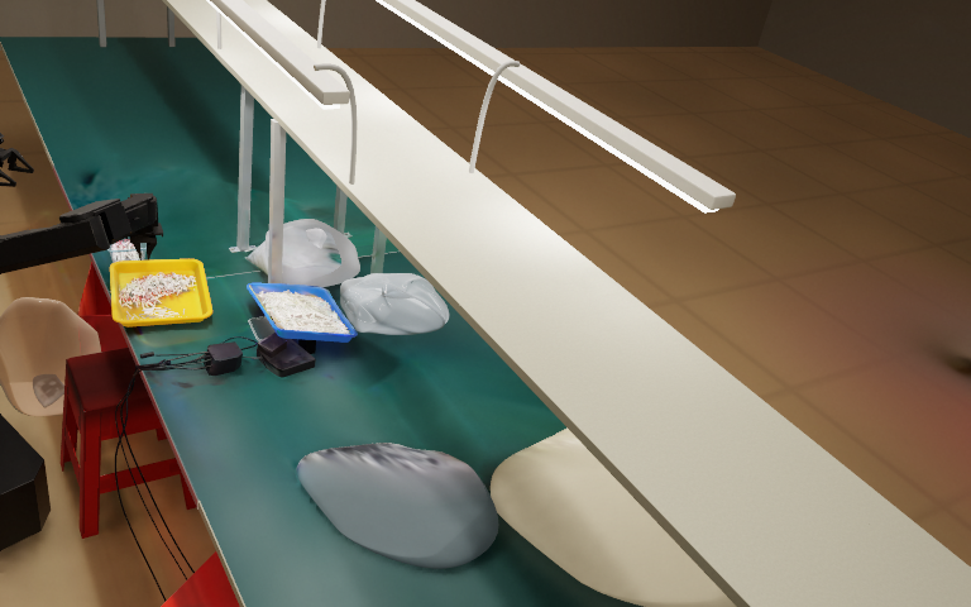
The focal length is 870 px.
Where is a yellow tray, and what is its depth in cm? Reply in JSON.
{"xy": [201, 304], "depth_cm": 252.7}
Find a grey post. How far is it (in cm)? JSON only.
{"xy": [280, 189], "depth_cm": 244.8}
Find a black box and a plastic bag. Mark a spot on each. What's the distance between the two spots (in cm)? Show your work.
Black box: at (286, 352), depth ≈ 236.8 cm
Plastic bag: at (390, 299), depth ≈ 243.3 cm
Gap in the image plane ≈ 31.1 cm
Depth gap = 243.3 − 236.8 = 6.5 cm
Total distance = √(gap in the image plane² + depth gap²) = √(31.1² + 6.5²) = 31.8 cm
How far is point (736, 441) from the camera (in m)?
1.437
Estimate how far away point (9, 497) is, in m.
2.483
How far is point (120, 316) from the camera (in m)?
2.404
